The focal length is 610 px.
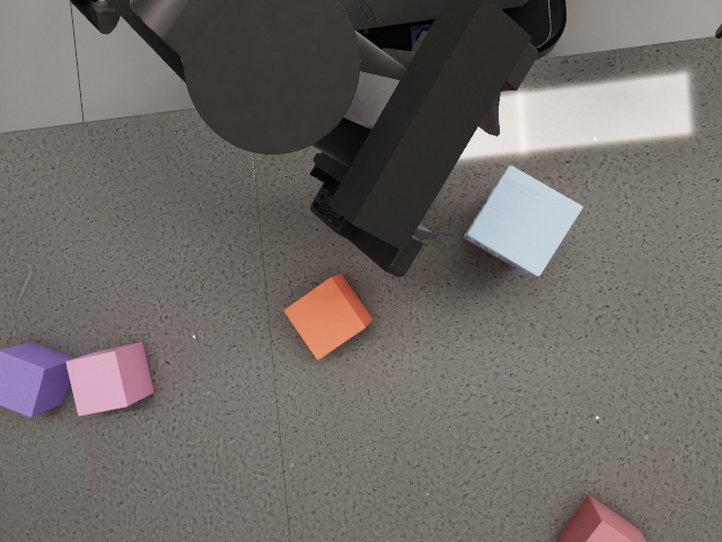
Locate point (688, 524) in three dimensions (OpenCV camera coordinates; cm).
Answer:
(30.4, 23.5, 57.0)

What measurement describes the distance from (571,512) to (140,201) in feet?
1.725

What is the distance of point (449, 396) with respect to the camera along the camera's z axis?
1.957 ft

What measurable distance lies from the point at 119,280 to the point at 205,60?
1.652 feet

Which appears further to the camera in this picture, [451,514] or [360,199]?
[451,514]

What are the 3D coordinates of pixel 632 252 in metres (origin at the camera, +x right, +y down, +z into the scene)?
(0.249, -0.017, 0.564)

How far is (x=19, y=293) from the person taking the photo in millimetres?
660

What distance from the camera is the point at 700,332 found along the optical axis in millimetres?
559

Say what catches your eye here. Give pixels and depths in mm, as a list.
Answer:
- blue block [512,233]: 417 mm
- pink block [130,370]: 606 mm
- orange block [334,318]: 554 mm

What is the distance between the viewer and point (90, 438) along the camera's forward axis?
657 mm

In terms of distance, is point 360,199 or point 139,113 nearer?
point 360,199

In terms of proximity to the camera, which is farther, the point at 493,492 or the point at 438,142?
the point at 493,492

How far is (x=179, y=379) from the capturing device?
63.8 centimetres

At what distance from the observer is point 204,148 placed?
619 mm

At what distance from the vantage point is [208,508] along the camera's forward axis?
2.104 ft

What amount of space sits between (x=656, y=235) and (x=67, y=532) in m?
0.677

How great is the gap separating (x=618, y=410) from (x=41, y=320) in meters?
0.595

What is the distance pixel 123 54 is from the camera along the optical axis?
153.5 centimetres
